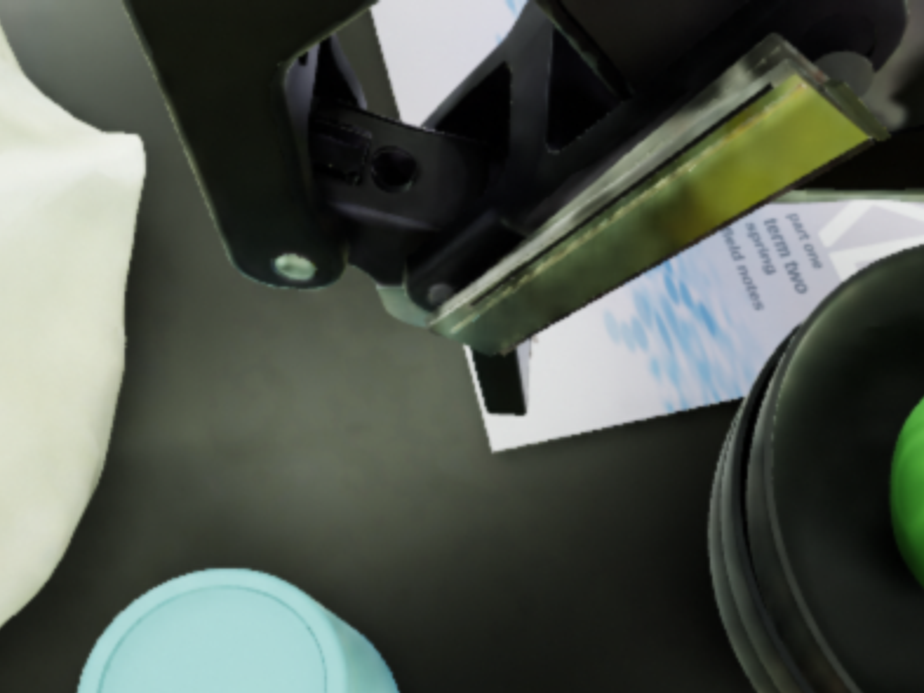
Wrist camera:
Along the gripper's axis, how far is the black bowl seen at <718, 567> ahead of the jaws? Roughly 9 centimeters.
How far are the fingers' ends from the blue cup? Roughly 13 centimeters.
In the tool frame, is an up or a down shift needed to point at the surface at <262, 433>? Up.
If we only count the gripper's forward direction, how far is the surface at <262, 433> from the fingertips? Roughly 12 centimeters.
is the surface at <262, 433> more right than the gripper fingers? No.
